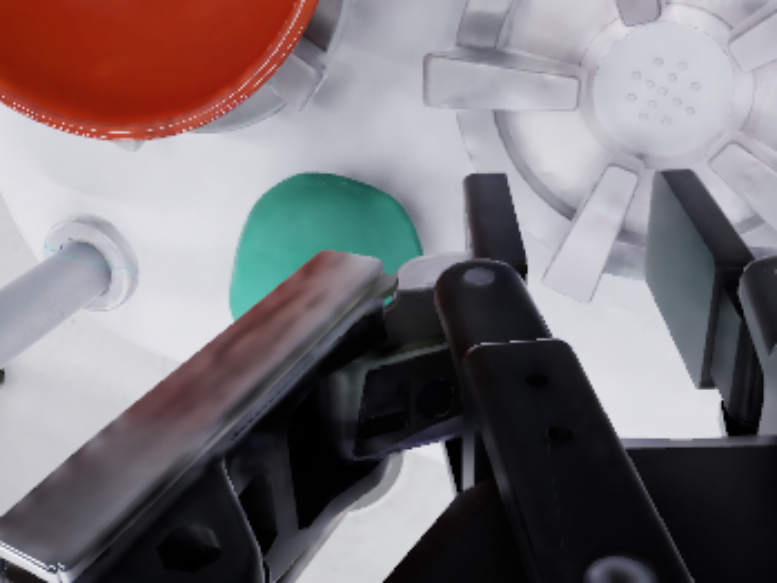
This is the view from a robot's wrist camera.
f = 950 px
Going 10in along the direction the fingers point: short of the spot at (128, 25) still?
1: Yes
2: No
2

Going 2.6in along the direction the fingers point: short of the spot at (461, 7) still?
1: No
2: Yes
2

Going 3.2in along the direction the fingers point: short of the spot at (749, 212) still?
1: No
2: Yes
2

Tell me the sideways offset of the spot at (128, 25) relative to the end effector.
1: right by 4.7in
2: left by 4.7in
2

to reach the spot at (461, 7) do the jaws go right?
1: Yes
2: No
2

How much do the fingers need to go left or right to get in line with the spot at (749, 212)?
1: right by 3.1in
2: left by 3.1in
1

